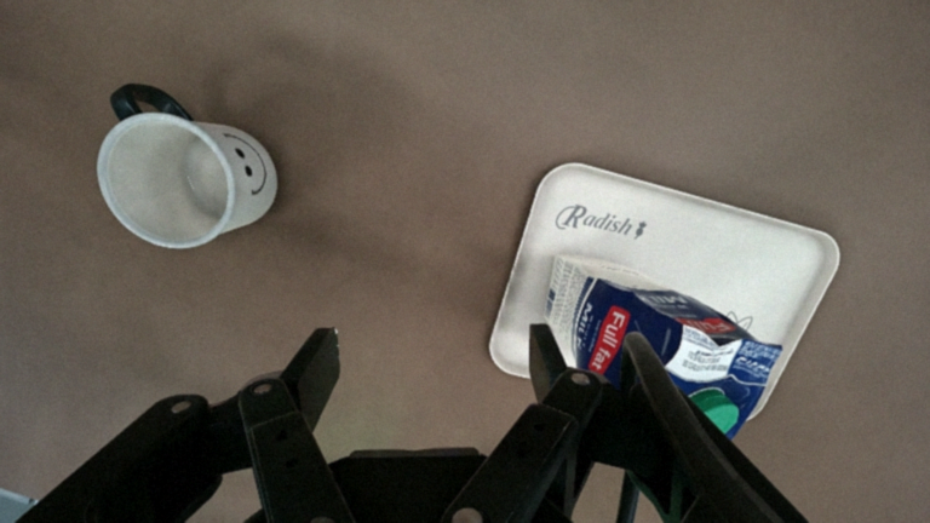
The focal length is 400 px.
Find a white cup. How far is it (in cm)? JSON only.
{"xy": [162, 170], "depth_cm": 33.7}
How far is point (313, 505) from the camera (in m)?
0.070
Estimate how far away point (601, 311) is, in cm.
26.4
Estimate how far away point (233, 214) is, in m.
0.301
